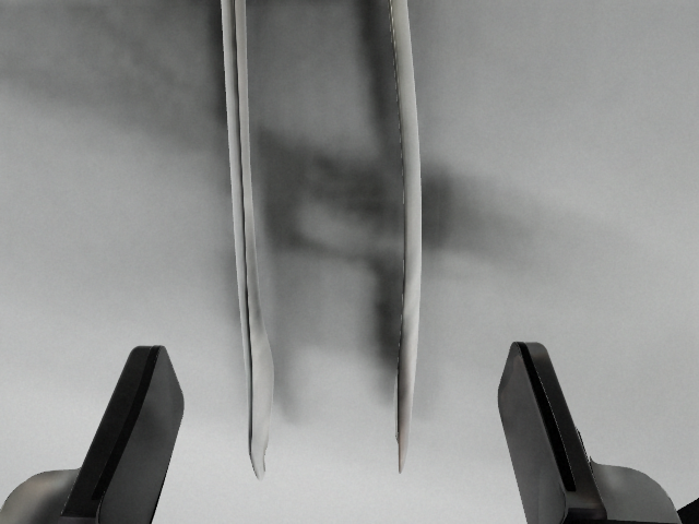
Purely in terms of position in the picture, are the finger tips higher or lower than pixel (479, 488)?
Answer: Higher.
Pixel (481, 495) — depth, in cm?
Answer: 28.0 cm.
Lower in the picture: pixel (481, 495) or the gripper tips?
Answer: Pixel (481, 495).
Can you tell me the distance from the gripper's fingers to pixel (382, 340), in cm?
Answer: 7.9 cm.
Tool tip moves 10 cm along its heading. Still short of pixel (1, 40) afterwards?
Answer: No.
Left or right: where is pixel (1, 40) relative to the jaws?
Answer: Left.
